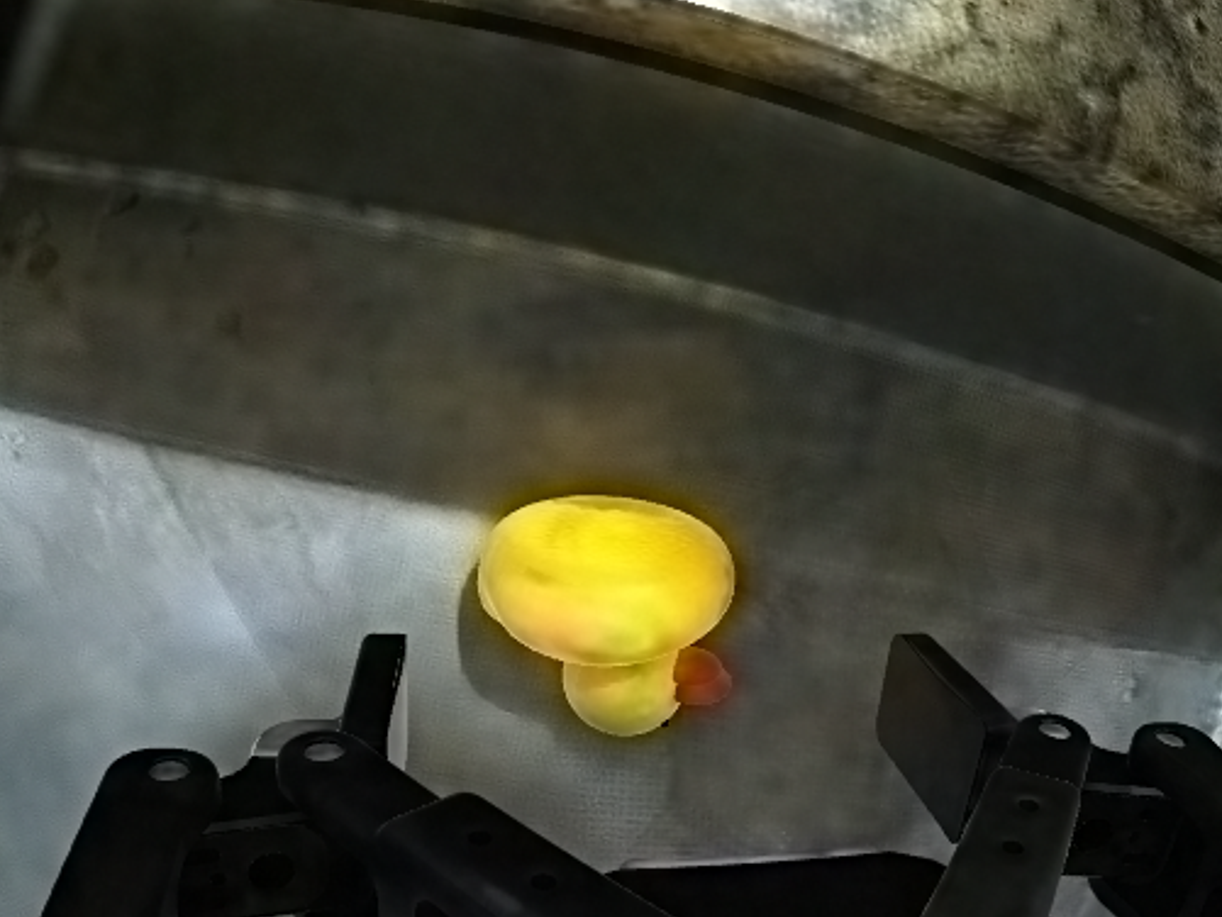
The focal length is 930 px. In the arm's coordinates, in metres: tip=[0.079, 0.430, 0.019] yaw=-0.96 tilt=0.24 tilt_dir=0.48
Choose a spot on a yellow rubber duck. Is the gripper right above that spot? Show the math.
Yellow rubber duck: pixel (615, 554)
Going straight down, the gripper lands at: (595, 607)
Gap right in the picture ≈ 0.006 m
Gap up in the picture ≈ 0.013 m
Picture right, in the arm's axes = (cos(yaw), sin(yaw)) = (cos(-0.96), sin(-0.96)) = (0.574, -0.819)
Picture up, in the arm's axes = (-sin(yaw), cos(yaw)) = (0.819, 0.574)
Move = gap right × picture right + gap up × picture up = 0.006 × (0.574, -0.819) + 0.013 × (0.819, 0.574) = (0.014, 0.003) m
New position = tip + move = (0.079, 0.430) + (0.014, 0.003) = (0.093, 0.433) m
Length of the move = √(0.014² + 0.003²) = 0.014 m
Lined up (within 0.02 m)? 0.014 < 0.02, so yes
